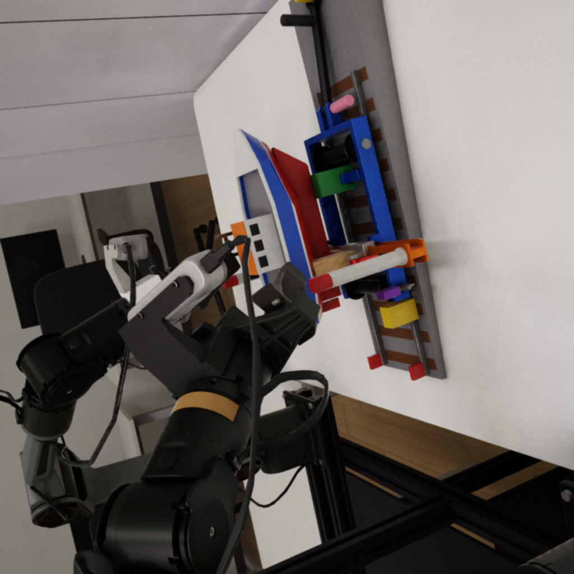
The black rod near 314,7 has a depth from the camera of 70 centimetres.
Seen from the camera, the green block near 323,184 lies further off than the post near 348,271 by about 12 centimetres.
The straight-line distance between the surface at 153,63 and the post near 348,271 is 71 centimetres.
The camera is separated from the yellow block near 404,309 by 70 centimetres.
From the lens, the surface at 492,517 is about 69 centimetres away.
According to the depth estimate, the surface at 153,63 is 109 centimetres from the camera.
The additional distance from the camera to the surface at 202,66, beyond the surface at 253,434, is 83 centimetres.
